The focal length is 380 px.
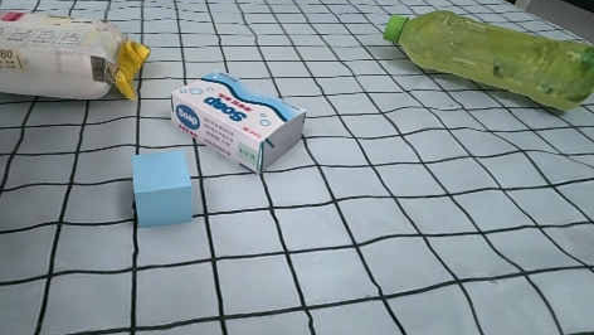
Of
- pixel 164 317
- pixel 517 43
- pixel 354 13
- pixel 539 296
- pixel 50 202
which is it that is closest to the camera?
pixel 164 317

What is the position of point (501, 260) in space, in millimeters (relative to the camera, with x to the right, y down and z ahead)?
(129, 60, 276)

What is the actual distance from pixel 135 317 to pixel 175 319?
2.2 cm

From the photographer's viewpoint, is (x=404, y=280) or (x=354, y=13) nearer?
(x=404, y=280)

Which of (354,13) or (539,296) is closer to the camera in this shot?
(539,296)

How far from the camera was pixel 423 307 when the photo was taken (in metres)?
0.236

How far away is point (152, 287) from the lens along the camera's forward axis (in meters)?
0.211

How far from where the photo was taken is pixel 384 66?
1.600ft

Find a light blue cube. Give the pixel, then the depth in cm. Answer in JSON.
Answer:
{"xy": [171, 203], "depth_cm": 23.4}

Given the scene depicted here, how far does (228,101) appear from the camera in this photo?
0.310 metres

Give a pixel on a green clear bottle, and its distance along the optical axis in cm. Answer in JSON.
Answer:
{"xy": [447, 47], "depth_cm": 45.3}

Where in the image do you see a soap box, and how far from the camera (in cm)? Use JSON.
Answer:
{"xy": [205, 113], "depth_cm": 29.6}

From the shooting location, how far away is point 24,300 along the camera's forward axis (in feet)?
0.617

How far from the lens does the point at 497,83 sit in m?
0.460

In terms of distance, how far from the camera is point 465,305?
0.240 m

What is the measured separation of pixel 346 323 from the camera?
0.723ft

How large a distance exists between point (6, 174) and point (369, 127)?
311 millimetres

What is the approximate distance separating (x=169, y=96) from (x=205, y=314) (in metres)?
0.232

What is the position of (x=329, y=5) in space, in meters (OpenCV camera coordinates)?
(0.045, -0.258, 0.624)

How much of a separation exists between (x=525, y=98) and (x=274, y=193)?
33.9cm
